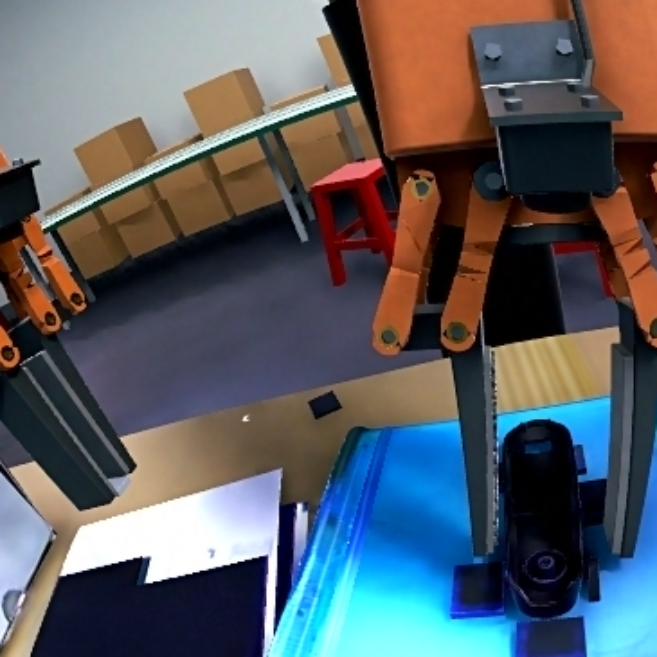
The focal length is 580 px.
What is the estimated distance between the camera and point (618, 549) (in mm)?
157

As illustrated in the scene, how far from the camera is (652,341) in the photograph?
0.141 meters

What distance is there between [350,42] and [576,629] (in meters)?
0.512

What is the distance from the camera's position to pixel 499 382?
0.310 metres

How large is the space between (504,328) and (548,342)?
27.3 centimetres

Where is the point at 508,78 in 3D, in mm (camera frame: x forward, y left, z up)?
(135, -45, 64)

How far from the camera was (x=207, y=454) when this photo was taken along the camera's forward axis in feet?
1.130

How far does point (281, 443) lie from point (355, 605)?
15.3 centimetres

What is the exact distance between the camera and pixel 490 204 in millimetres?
148

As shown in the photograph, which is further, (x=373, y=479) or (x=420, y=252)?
(x=373, y=479)

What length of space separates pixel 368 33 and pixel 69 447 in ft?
0.571

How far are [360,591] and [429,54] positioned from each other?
17.0 centimetres

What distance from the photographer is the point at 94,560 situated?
0.281m

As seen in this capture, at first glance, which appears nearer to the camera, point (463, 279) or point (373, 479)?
point (463, 279)

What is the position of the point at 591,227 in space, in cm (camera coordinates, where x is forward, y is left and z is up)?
(14.6, -7.0, 3.0)

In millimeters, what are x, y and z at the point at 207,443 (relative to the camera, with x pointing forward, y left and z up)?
(356, 76, -72)

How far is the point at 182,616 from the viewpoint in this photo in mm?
225

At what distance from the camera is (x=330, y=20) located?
0.516 meters

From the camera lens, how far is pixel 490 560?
18.4 cm

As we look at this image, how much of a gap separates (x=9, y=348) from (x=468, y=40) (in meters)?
0.176
